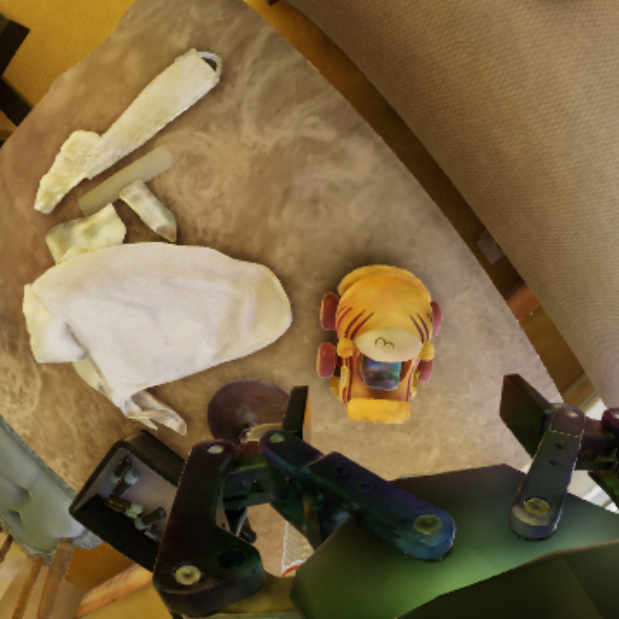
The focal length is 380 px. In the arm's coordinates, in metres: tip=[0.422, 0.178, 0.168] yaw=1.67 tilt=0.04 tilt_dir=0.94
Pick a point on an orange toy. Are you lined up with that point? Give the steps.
Orange toy: pixel (372, 346)
Spot straight below the gripper: (373, 321)
Error right in the image ≈ -0.001 m
Error up in the image ≈ -0.015 m
Image right, in the arm's axes = (cos(yaw), sin(yaw)) = (cos(1.67), sin(1.67)) = (-0.099, 0.995)
Image up, in the arm's axes = (-sin(yaw), cos(yaw)) = (-0.995, -0.099)
Move = error right · image right + error up · image up = -0.001 · (-0.099, 0.995) + (-0.015) · (-0.995, -0.099) = (0.015, 0.000) m
Target = tip + move = (0.422, 0.178) + (0.015, 0.000) = (0.437, 0.178) m
Length of the move = √(0.015² + 0.000²) = 0.015 m
Lined up (within 0.02 m)? 0.015 < 0.02, so yes
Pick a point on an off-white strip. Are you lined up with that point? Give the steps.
Off-white strip: pixel (173, 99)
Spot straight below the gripper: (373, 321)
Error right in the image ≈ -0.156 m
Error up in the image ≈ 0.183 m
Image right, in the arm's axes = (cos(yaw), sin(yaw)) = (cos(1.67), sin(1.67)) = (-0.099, 0.995)
Image up, in the arm's axes = (-sin(yaw), cos(yaw)) = (-0.995, -0.099)
Move = error right · image right + error up · image up = -0.156 · (-0.099, 0.995) + 0.183 · (-0.995, -0.099) = (-0.167, -0.173) m
Target = tip + move = (0.422, 0.178) + (-0.167, -0.173) = (0.255, 0.005) m
Length of the move = √((-0.167)² + (-0.173)²) = 0.240 m
Lined up (within 0.02 m)? 0.240 ≥ 0.02, so no
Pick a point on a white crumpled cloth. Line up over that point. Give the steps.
White crumpled cloth: pixel (194, 308)
Spot straight below the gripper: (373, 321)
Error right in the image ≈ -0.136 m
Error up in the image ≈ 0.009 m
Image right, in the arm's axes = (cos(yaw), sin(yaw)) = (cos(1.67), sin(1.67)) = (-0.099, 0.995)
Image up, in the arm's axes = (-sin(yaw), cos(yaw)) = (-0.995, -0.099)
Move = error right · image right + error up · image up = -0.136 · (-0.099, 0.995) + 0.009 · (-0.995, -0.099) = (0.005, -0.136) m
Target = tip + move = (0.422, 0.178) + (0.005, -0.136) = (0.427, 0.042) m
Length of the move = √(0.005² + (-0.136)²) = 0.136 m
Lined up already (within 0.02 m)? 0.136 ≥ 0.02, so no
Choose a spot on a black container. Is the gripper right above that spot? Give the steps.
Black container: pixel (121, 533)
Spot straight below the gripper: (373, 321)
Error right in the image ≈ -0.296 m
Error up in the image ≈ -0.263 m
Image right, in the arm's axes = (cos(yaw), sin(yaw)) = (cos(1.67), sin(1.67)) = (-0.099, 0.995)
Image up, in the arm's axes = (-sin(yaw), cos(yaw)) = (-0.995, -0.099)
Move = error right · image right + error up · image up = -0.296 · (-0.099, 0.995) + (-0.263) · (-0.995, -0.099) = (0.291, -0.268) m
Target = tip + move = (0.422, 0.178) + (0.291, -0.268) = (0.713, -0.090) m
Length of the move = √(0.291² + (-0.268)²) = 0.396 m
Lined up (within 0.02 m)? 0.396 ≥ 0.02, so no
